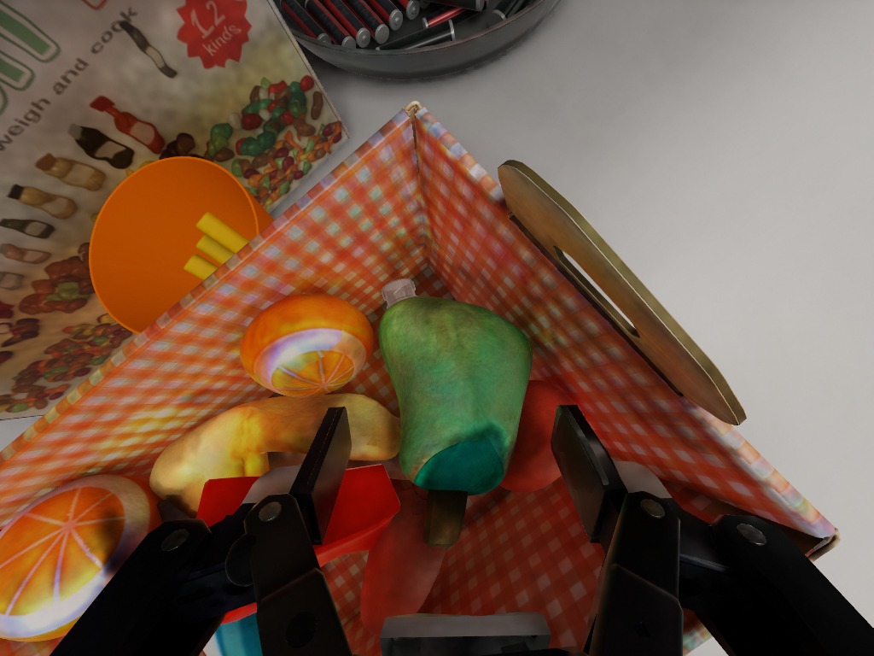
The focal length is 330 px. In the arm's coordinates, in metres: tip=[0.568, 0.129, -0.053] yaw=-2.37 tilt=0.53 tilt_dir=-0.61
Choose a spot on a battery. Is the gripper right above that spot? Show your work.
Battery: at (373, 24)
Where the gripper would land: (455, 398)
Offset right in the picture: about -0.051 m
Offset up in the picture: about 0.233 m
Picture right, in the arm's axes = (cos(yaw), sin(yaw)) = (cos(-2.37), sin(-2.37)) = (-0.717, -0.697)
Picture up, in the arm's axes = (-sin(yaw), cos(yaw)) = (0.697, -0.717)
Move = offset right * picture right + offset up * picture up = -0.051 * (-0.717, -0.697) + 0.233 * (0.697, -0.717) = (0.199, -0.132) m
Target = tip + move = (0.568, 0.129) + (0.199, -0.132) = (0.767, -0.003) m
Length of the move = sqrt(0.199^2 + (-0.132)^2) = 0.239 m
Lined up (within 0.02 m)? 0.239 >= 0.02, so no
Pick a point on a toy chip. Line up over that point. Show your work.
Toy chip: at (217, 228)
Where the gripper would land: (455, 398)
Offset right in the picture: about -0.125 m
Offset up in the picture: about 0.089 m
Picture right, in the arm's axes = (cos(yaw), sin(yaw)) = (cos(-2.37), sin(-2.37)) = (-0.717, -0.697)
Picture up, in the arm's axes = (-sin(yaw), cos(yaw)) = (0.697, -0.717)
Move = offset right * picture right + offset up * picture up = -0.125 * (-0.717, -0.697) + 0.089 * (0.697, -0.717) = (0.152, 0.023) m
Target = tip + move = (0.568, 0.129) + (0.152, 0.023) = (0.720, 0.152) m
Length of the move = sqrt(0.152^2 + 0.023^2) = 0.154 m
Already lined up (within 0.02 m)? 0.154 >= 0.02, so no
